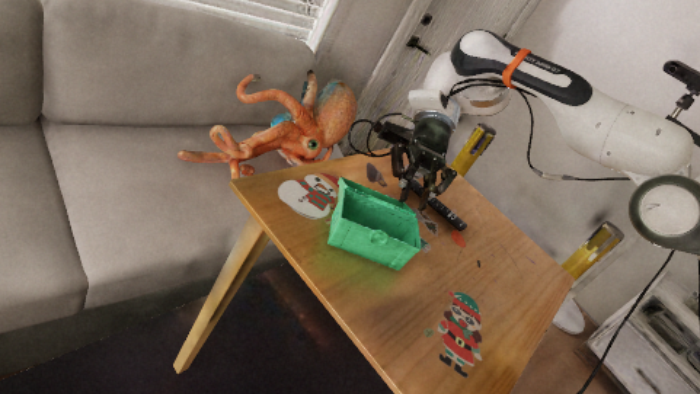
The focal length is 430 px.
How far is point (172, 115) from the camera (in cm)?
144.4
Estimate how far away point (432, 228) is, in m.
0.845
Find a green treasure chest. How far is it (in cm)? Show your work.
Location: (396, 247)
Endpoints: (335, 210), (420, 242)
Apparent size = sqrt((420 - 335)^2 + (242 - 210)^2) = 91 px
Physical size: about 14.6 cm
Depth = focal length * physical size / apparent size = 430 * 14.6 / 91 = 69.0 cm
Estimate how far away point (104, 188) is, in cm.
115.8
